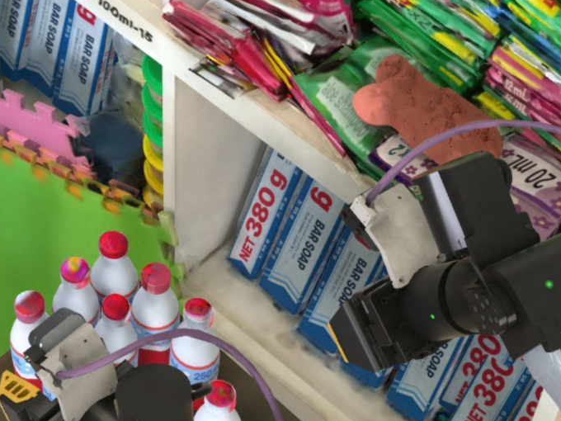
Between the soap bar at 481,401 and the sachet at 247,59, the one more in the foreground is the sachet.
The estimated depth of the spot at 157,162 from the camera is 2.13 m.
From where the picture was taken, the spot at 457,31 is about 1.68 m away.
Between the soap bar at 481,401 and the sachet at 247,59, the distance is 0.59 m.
In this image, the spot at 320,258 is behind the spot at 483,169 by roughly 0.92 m.
Of the spot at 27,276 and the spot at 205,378, the one sitting further away is the spot at 27,276.
